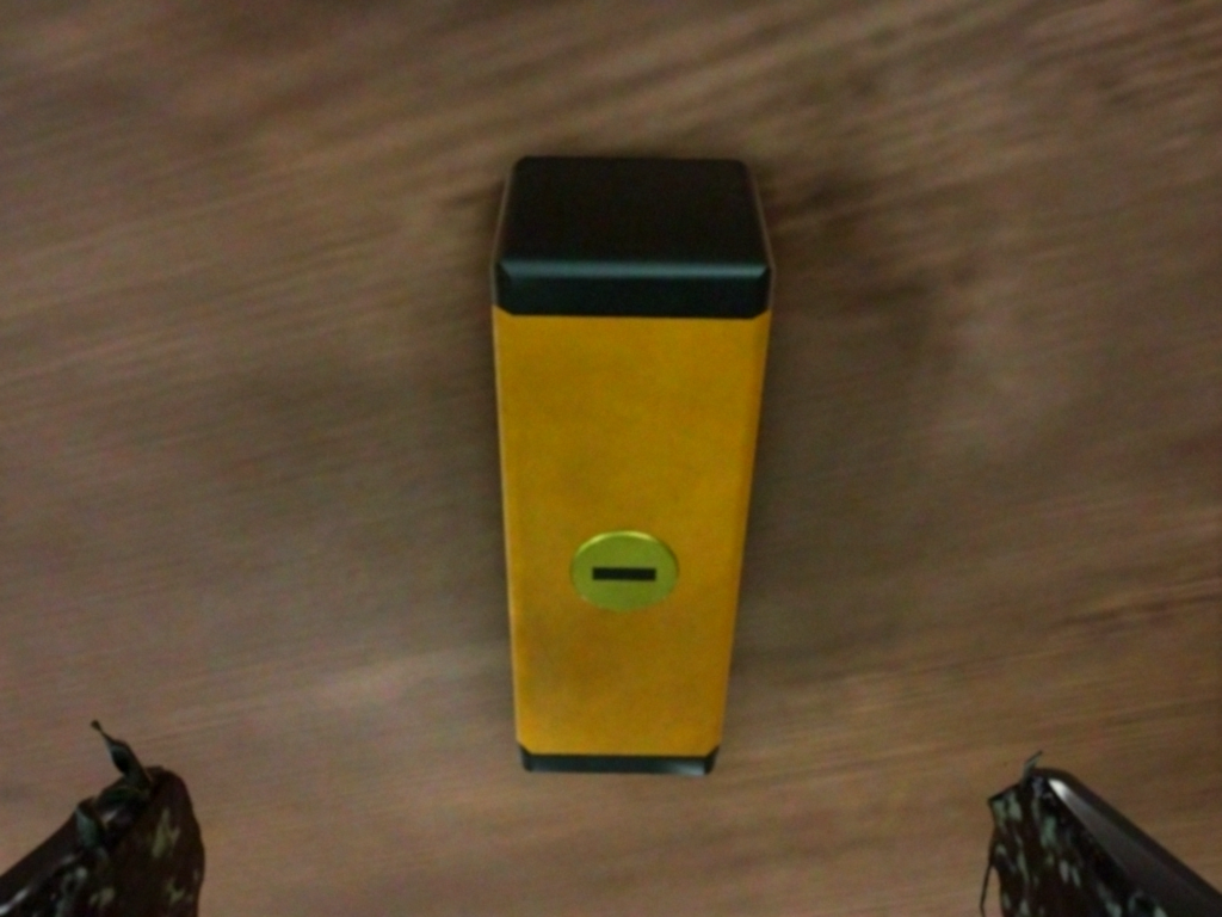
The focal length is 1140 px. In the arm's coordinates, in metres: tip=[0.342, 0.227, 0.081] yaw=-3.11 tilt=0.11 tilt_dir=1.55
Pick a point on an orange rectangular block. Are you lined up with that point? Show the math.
Orange rectangular block: pixel (609, 382)
Going straight down, the gripper lands at: (609, 594)
Gap right in the picture ≈ 0.000 m
Gap up in the picture ≈ 0.028 m
Picture right, in the arm's axes = (cos(yaw), sin(yaw)) = (cos(-3.11), sin(-3.11)) = (-1.000, -0.032)
Picture up, in the arm's axes = (-sin(yaw), cos(yaw)) = (0.032, -1.000)
Move = gap right × picture right + gap up × picture up = 0.000 × (-1.000, -0.032) + 0.028 × (0.032, -1.000) = (0.001, -0.028) m
Target = tip + move = (0.342, 0.227) + (0.001, -0.028) = (0.343, 0.199) m
Length of the move = √(0.001² + (-0.028)²) = 0.028 m
Lined up (within 0.02 m)? 0.028 ≥ 0.02, so no
